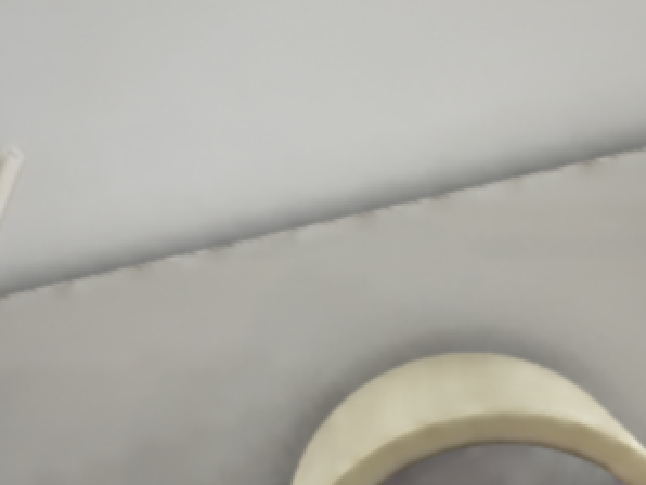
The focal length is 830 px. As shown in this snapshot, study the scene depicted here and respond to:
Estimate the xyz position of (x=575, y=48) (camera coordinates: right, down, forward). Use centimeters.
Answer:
(6.5, -5.0, 21.5)

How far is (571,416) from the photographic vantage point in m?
0.155

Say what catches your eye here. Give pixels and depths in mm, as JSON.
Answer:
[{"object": "pale yellow tape roll", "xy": [438, 408], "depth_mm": 161}]

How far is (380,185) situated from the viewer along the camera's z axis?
219mm

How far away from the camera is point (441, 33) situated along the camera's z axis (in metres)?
0.216

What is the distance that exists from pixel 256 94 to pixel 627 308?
0.111 metres

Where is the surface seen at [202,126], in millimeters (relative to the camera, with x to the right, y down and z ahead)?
(-31, -30, 220)

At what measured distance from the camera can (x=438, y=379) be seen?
0.180 meters

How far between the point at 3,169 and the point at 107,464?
82 millimetres

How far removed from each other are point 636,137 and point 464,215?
0.051 metres

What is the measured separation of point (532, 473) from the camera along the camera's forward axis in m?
0.214

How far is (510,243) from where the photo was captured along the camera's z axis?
21.0cm

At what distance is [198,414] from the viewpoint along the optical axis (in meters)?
0.216

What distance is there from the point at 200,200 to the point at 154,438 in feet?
0.210

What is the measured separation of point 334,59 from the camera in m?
0.217
